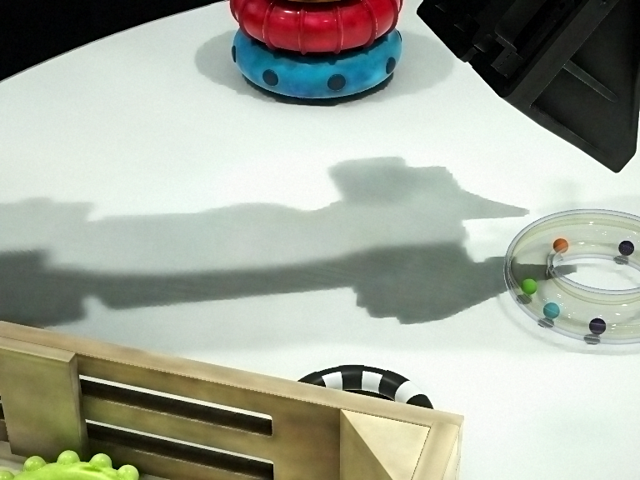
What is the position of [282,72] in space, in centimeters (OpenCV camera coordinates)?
(-2.0, -9.1, 68.6)

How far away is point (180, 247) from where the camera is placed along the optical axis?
1.895 ft

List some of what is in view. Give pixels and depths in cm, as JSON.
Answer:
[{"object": "clear ring", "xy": [550, 308], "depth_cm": 51.1}]

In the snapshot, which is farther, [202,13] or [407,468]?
[202,13]

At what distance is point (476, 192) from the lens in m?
0.618

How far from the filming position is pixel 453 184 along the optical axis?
0.624m

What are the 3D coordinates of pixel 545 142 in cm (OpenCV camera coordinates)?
(11.8, -5.1, 66.0)

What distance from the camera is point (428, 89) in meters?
0.711

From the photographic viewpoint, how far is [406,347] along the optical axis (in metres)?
0.516

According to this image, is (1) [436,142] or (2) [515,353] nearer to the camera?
(2) [515,353]

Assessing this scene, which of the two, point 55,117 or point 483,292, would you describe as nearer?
point 483,292

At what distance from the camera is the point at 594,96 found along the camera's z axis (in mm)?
497

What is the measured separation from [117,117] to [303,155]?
0.360 feet

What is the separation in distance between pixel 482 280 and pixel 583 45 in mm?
122

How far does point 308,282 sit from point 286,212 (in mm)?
59

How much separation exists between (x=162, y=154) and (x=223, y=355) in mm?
171

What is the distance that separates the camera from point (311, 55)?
2.250ft

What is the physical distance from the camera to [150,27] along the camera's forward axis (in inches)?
30.86
